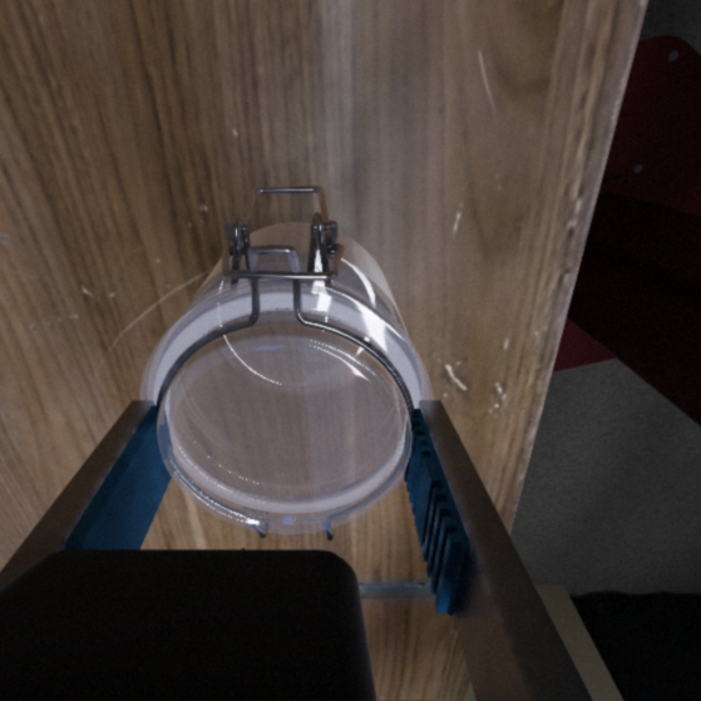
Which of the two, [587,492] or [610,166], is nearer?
[610,166]

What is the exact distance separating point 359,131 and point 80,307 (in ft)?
0.513

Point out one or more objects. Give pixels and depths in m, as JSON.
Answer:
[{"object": "clear hinged jar", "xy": [245, 395], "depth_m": 0.104}]

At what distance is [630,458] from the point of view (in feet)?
4.807

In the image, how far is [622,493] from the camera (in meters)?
1.539

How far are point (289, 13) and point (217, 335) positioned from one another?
0.454ft

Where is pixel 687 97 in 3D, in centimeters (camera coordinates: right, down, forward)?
(48.5, -36.3, 70.5)

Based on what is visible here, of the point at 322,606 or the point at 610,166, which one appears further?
the point at 610,166

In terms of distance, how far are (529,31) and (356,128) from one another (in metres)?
0.071

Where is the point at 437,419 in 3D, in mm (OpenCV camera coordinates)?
(21, 18, 111)

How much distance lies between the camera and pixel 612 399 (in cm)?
135.2

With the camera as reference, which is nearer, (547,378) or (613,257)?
(547,378)

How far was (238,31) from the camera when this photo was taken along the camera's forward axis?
0.172 meters

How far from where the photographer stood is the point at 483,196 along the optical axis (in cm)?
20.5

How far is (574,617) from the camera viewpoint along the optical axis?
5.373ft

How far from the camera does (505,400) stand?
0.257 m

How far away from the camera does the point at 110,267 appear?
0.678 feet

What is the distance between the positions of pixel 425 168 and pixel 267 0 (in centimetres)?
8.5
